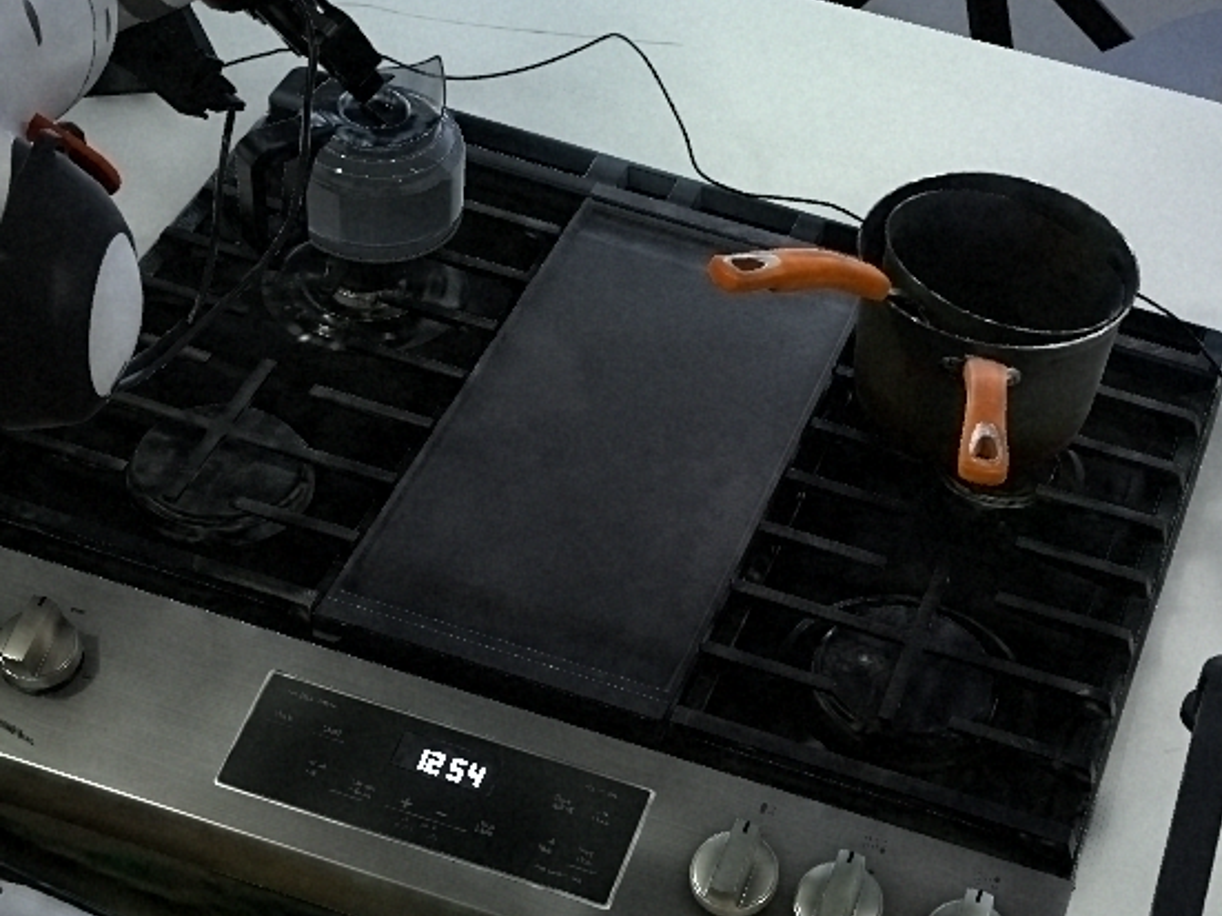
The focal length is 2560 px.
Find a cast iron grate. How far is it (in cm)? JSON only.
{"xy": [914, 646], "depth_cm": 163.3}
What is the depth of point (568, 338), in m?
1.815
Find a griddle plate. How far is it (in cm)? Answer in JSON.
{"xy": [544, 562], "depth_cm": 165.0}
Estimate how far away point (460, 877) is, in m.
1.513
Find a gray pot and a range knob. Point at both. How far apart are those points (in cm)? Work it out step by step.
Gray pot: pixel (981, 429), depth: about 153.5 cm
Range knob: pixel (748, 866), depth: about 149.4 cm
Offset across the image: about 29.1 cm
Depth offset = 153.5 - 149.4 = 4.1 cm
Distance = sqrt(offset across the image^2 + depth offset^2) = sqrt(29.1^2 + 4.1^2) = 29.4 cm
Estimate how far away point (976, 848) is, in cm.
154.7
